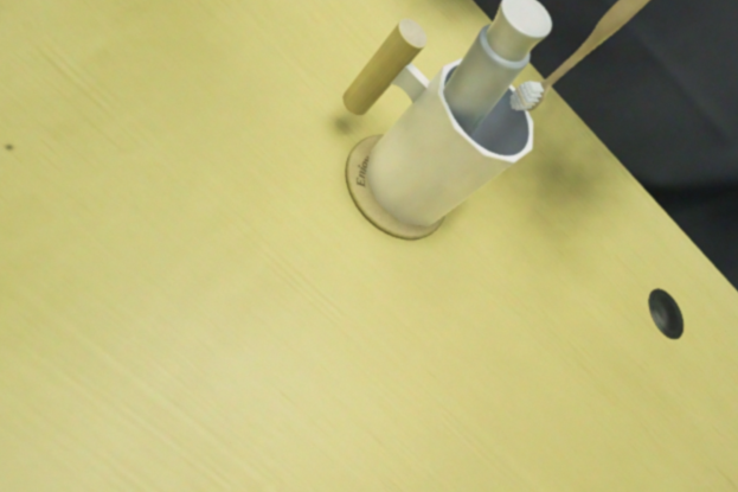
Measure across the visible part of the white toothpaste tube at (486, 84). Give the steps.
True span ≈ 3.4 cm
Edge pixels: (458, 64), (502, 96)
Span in the image = √((502 - 458)² + (96 - 64)²) = 54 px
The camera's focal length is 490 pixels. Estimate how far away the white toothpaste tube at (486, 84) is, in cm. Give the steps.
Depth = focal length × true span / span in the image = 490 × 3.4 / 54 = 30.9 cm
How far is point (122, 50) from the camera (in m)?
0.34
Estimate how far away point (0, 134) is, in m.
0.29
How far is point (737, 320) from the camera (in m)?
0.62
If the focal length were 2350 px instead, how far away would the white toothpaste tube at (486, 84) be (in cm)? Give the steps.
Depth = focal length × true span / span in the image = 2350 × 3.4 / 54 = 148.0 cm
